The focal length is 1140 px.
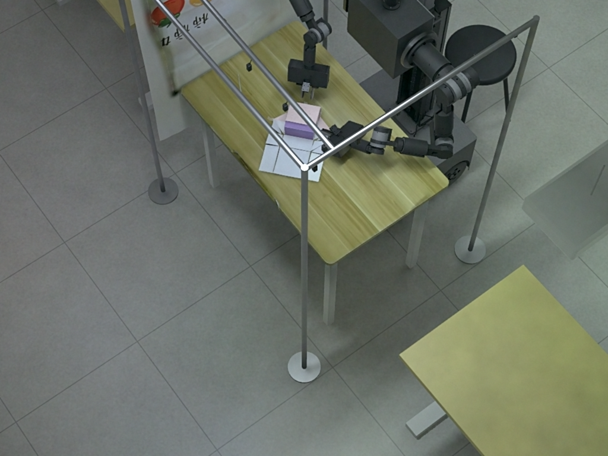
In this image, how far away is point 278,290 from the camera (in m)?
5.001

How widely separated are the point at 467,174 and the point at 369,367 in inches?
42.19

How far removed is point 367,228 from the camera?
430.8 cm

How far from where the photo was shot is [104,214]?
203.92 inches

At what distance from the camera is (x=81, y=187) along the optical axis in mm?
5247

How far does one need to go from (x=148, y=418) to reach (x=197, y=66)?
1.468m

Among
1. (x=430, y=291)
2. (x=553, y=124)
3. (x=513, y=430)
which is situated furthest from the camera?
(x=553, y=124)

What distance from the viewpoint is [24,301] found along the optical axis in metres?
4.976

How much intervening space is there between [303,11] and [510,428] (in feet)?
5.501

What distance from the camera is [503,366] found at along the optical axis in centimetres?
404.7

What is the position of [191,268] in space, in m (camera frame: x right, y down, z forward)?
(-0.501, 0.178, 5.052)

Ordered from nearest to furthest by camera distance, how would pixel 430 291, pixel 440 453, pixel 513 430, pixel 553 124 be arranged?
pixel 513 430
pixel 440 453
pixel 430 291
pixel 553 124

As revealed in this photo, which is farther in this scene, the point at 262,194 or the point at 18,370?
the point at 262,194

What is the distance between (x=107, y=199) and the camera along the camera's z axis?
5.217 m

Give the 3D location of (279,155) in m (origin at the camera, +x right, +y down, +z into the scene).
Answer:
(-0.097, -0.283, 4.449)

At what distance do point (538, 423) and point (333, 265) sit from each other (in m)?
0.938

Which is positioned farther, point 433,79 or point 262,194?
point 262,194

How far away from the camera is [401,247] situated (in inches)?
200.85

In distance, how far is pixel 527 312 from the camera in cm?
414.6

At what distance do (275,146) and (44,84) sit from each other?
1603 mm

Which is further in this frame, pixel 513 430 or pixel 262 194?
pixel 262 194

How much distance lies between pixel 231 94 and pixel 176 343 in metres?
1.105

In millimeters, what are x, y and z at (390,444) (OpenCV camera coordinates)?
(358, 891, 4674)
